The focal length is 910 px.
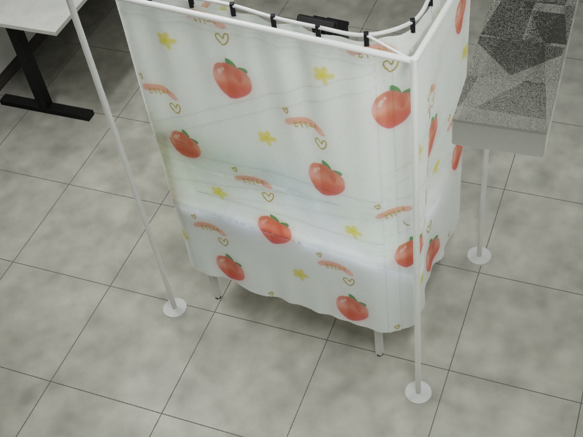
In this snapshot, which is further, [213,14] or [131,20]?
[131,20]

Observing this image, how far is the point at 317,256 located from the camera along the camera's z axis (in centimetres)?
386.8

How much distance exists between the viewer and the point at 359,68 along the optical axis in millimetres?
2964

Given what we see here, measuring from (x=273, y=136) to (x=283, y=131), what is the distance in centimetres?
6.5

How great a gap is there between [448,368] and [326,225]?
1.04m

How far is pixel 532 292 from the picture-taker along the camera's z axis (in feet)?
14.62

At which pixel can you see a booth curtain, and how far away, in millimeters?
(270, 145), 3497 millimeters

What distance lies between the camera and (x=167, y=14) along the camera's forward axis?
319.8cm

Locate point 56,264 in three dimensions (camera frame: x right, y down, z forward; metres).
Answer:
(-1.256, 0.246, 4.924)

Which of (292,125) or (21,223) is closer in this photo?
(292,125)

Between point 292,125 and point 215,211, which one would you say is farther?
point 215,211

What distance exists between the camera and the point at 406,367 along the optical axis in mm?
4248

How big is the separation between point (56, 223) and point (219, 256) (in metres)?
1.32

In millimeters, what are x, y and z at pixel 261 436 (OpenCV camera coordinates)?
(-133, 975, 4096)

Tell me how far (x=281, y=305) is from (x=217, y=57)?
5.484 feet

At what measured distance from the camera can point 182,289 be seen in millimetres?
4710

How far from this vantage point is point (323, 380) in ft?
13.96

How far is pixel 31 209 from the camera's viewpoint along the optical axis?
5223mm
